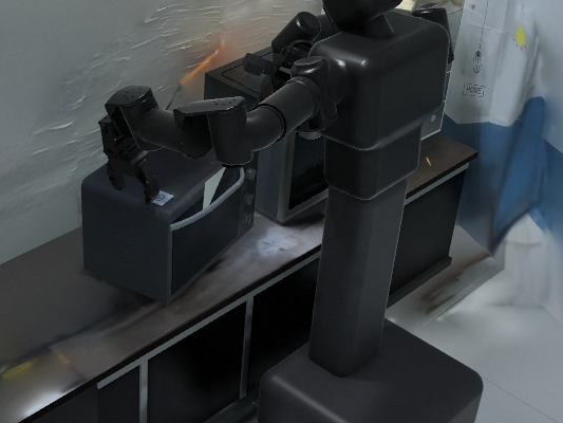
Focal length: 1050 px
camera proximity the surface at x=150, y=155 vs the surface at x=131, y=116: The surface at x=131, y=116
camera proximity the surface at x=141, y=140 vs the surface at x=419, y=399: The surface at x=141, y=140
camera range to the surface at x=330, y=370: 283 cm
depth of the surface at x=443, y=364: 290 cm
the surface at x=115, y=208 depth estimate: 253 cm
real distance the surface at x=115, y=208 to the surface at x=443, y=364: 102 cm
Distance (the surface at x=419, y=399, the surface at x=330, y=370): 25 cm
